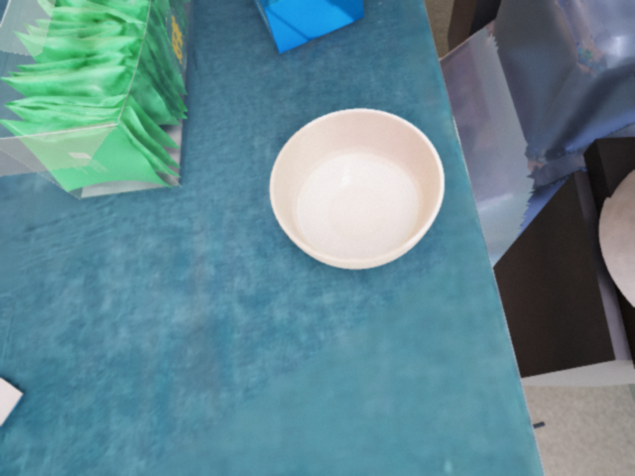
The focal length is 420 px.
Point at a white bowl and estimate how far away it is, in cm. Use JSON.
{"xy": [348, 206], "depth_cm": 32.9}
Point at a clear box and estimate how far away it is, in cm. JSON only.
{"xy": [102, 175], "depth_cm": 33.5}
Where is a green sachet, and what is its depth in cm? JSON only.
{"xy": [29, 114], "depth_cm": 29.5}
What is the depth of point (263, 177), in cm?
35.7
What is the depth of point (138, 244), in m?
0.348
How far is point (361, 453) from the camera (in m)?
0.271
